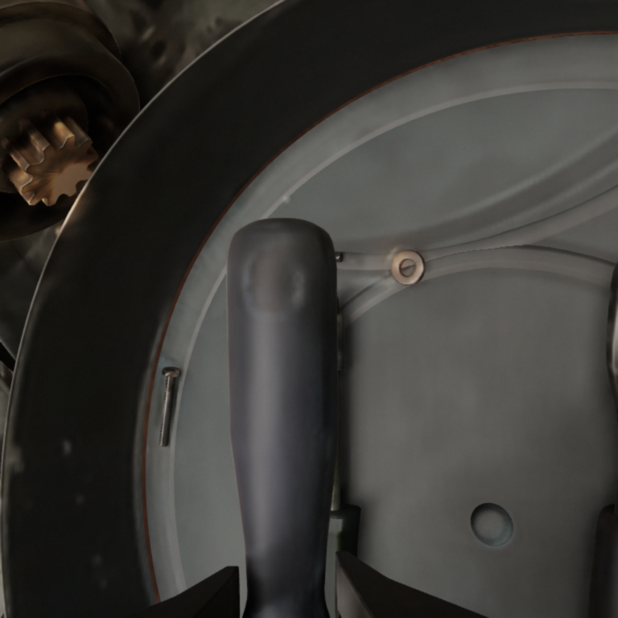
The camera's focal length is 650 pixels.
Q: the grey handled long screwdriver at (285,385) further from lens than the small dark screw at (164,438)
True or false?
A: False
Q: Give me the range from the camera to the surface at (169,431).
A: About 27.7cm
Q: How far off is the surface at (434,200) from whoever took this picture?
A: About 22.0cm
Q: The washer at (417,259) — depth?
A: About 21.9cm
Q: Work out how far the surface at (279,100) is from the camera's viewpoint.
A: About 21.8cm
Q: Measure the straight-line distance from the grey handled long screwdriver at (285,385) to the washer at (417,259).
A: About 10.5cm
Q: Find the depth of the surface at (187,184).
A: About 23.5cm
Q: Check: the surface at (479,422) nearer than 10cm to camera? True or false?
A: False
